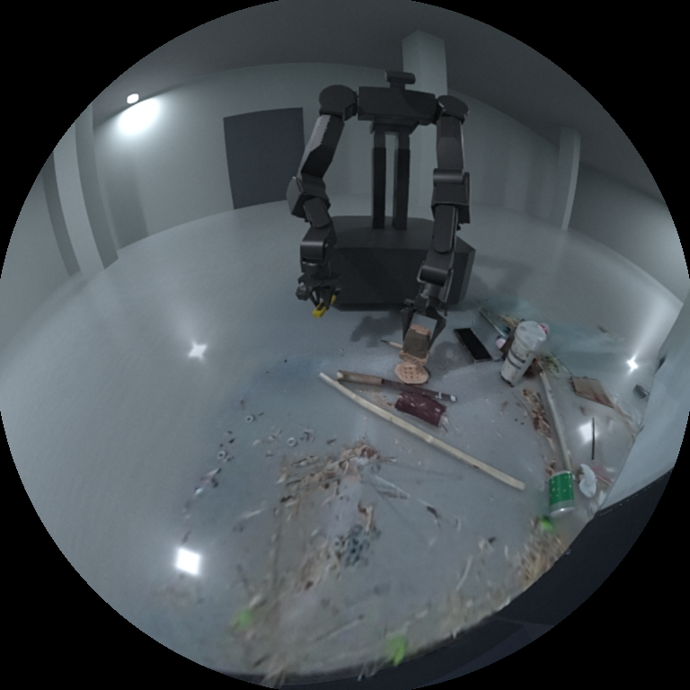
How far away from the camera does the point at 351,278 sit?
796mm

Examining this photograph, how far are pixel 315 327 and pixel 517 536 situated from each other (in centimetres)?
83.5

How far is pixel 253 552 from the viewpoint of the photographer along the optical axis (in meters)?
0.309

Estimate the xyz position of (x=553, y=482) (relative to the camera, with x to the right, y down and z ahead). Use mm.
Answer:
(457, 299, 326)

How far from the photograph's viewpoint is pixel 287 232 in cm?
193.7

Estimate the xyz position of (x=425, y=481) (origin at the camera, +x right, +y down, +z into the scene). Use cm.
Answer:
(16.5, 27.9, 42.3)

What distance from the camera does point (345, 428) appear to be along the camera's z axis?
533 millimetres

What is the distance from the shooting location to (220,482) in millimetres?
418

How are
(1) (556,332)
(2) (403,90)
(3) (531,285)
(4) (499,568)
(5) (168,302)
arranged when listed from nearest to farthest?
(4) (499,568) < (2) (403,90) < (1) (556,332) < (5) (168,302) < (3) (531,285)

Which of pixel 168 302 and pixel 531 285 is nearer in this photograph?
pixel 168 302

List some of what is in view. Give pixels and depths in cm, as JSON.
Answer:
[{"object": "green drink can", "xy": [565, 496], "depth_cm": 27.9}, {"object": "long chisel", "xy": [429, 393], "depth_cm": 59.0}, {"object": "black smartphone", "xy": [465, 338], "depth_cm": 75.0}, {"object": "tan carved block", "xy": [416, 349], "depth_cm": 55.2}, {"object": "long pale bar", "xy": [563, 445], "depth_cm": 40.1}, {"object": "long pale stick", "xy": [500, 477], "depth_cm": 39.4}]

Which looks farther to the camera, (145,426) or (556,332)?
(556,332)

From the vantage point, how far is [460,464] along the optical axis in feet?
1.446

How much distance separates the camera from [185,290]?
1152mm

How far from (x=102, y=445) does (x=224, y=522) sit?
0.506 metres

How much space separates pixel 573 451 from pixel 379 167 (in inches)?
44.83

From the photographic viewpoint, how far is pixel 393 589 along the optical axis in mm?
258

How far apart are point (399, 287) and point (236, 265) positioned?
3.529 feet
